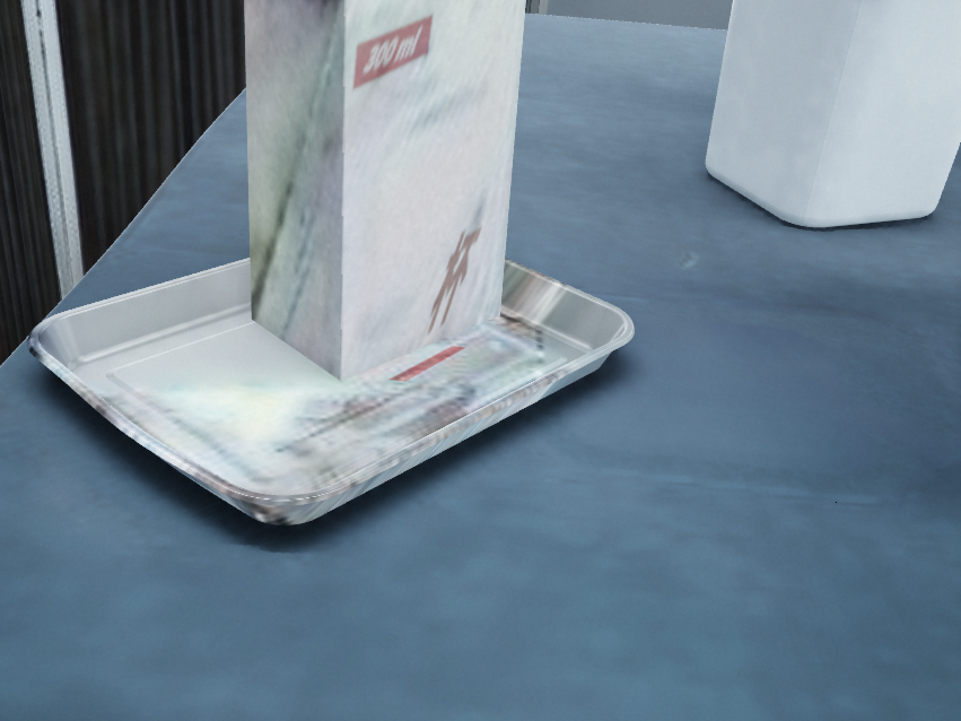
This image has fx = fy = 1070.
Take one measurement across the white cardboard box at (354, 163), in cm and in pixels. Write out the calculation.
True size ≈ 13.4 cm
Opposite edges: (247, 163), (512, 163)
Size in pixels = 512 − 247 = 265 px
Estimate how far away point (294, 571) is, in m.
0.41
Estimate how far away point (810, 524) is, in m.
0.45
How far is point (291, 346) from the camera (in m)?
0.55
